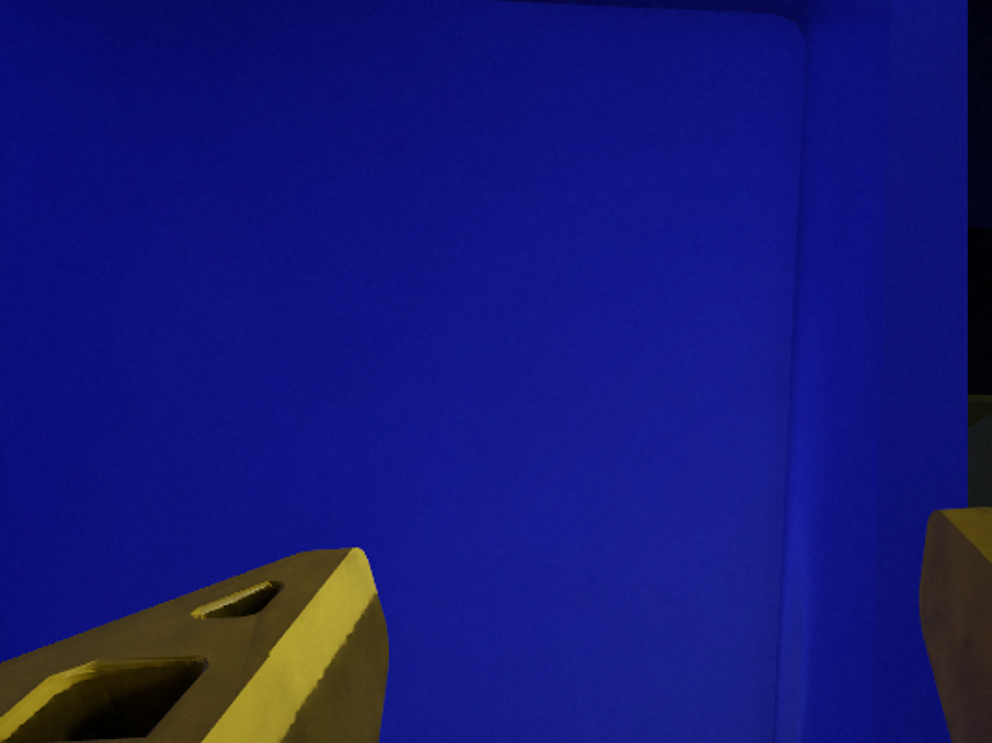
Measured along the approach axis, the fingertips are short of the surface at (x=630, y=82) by 35.3 centimetres.
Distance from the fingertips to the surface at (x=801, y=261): 28.9 centimetres.
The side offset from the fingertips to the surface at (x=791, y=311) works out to 6.9 centimetres to the right.
